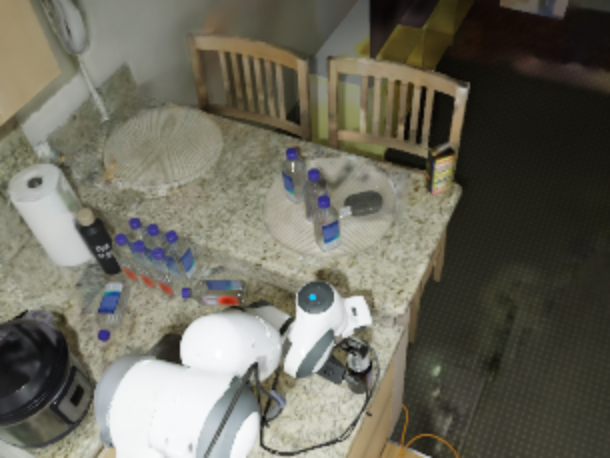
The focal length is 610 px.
By my estimate, the spot at (53,453) is 4.8 feet from the camera.
Of the spot at (535,293) and the spot at (385,383), nearest the camera position is the spot at (385,383).
Of the spot at (147,129) and the spot at (215,57), the one with the larger depth is the spot at (215,57).
